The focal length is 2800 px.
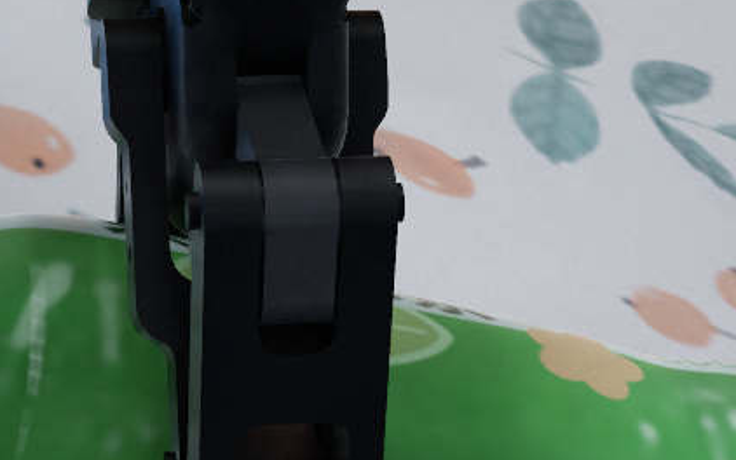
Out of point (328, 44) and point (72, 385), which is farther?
point (72, 385)

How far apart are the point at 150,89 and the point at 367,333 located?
0.054 m

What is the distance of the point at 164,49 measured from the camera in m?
0.384

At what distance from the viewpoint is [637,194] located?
651mm

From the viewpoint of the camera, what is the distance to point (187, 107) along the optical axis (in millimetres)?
367

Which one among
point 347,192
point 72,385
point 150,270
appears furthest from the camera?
point 72,385

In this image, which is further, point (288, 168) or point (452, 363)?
point (452, 363)

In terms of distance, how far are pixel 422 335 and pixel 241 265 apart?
0.114 metres

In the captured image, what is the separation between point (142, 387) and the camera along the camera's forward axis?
0.421 metres

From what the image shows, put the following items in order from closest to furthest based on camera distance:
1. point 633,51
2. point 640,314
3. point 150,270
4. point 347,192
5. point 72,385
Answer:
point 347,192
point 150,270
point 72,385
point 640,314
point 633,51

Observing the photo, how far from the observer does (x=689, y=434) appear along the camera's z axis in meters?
0.463

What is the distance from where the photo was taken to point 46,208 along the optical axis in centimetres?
54.9

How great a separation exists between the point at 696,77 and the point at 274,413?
0.374m

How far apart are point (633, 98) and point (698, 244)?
5.8 centimetres

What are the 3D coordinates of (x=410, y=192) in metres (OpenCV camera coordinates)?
(0.009, -0.008, 0.608)

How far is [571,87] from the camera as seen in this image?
2.226 feet

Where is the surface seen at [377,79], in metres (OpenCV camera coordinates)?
(0.001, -0.021, 0.390)

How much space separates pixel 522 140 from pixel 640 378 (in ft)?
0.611

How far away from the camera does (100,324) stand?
424 mm

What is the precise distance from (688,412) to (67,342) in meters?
0.110

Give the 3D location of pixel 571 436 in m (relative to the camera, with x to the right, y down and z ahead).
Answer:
(0.033, 0.033, 0.450)

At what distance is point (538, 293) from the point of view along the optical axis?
1.957 ft

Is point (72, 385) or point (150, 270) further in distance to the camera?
point (72, 385)
